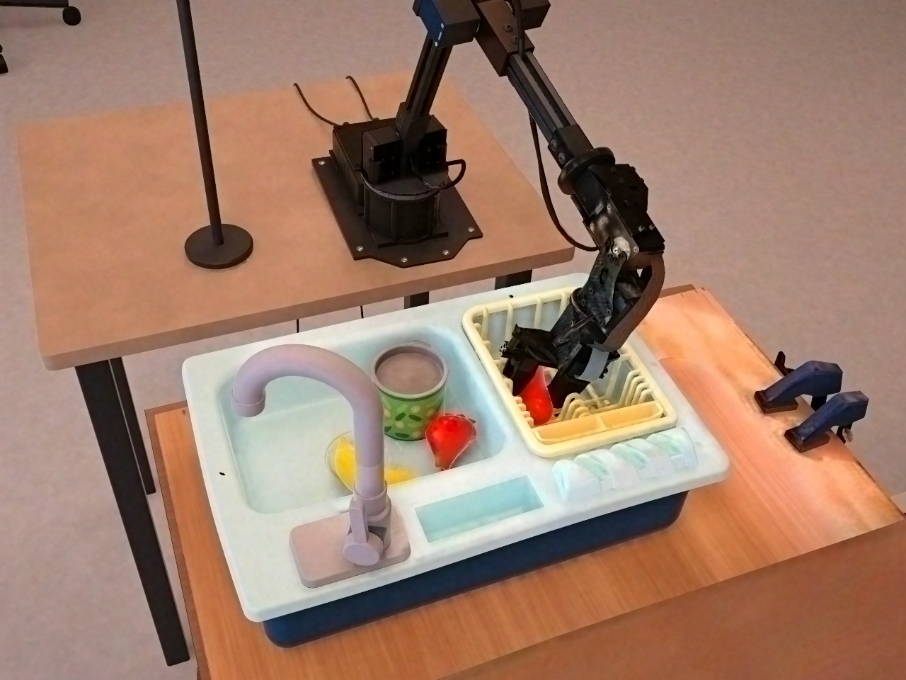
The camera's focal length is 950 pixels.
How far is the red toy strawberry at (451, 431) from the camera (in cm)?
79.5
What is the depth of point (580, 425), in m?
0.767
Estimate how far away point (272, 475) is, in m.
0.786
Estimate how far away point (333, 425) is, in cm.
83.1
